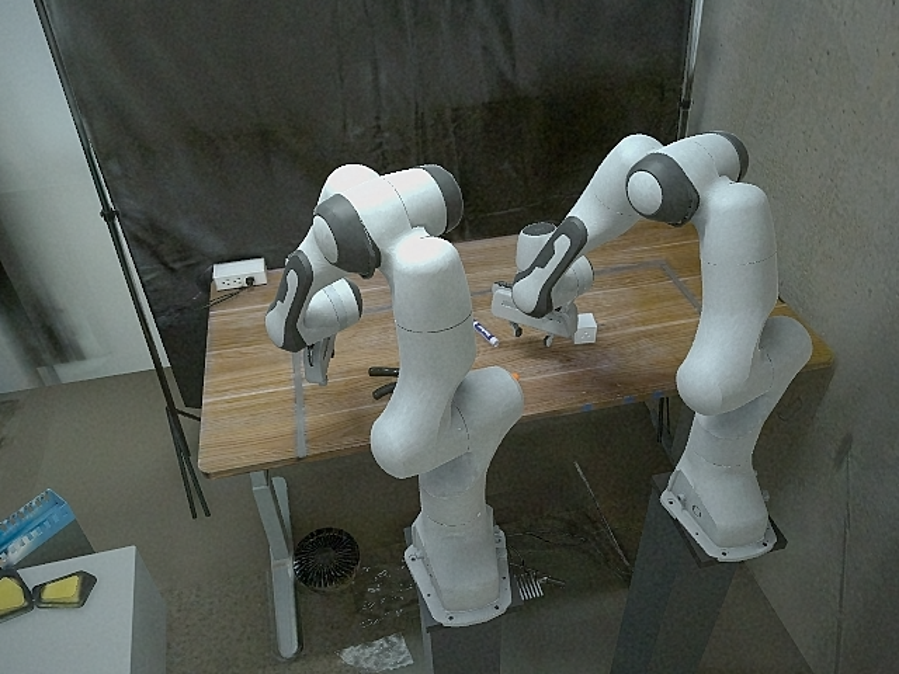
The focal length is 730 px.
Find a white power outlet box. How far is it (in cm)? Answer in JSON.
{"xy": [256, 275], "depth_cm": 199.9}
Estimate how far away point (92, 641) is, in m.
1.812
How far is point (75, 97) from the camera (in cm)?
162.0
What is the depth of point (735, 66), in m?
1.960
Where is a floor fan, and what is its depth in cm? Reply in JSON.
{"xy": [337, 559], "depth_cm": 224.3}
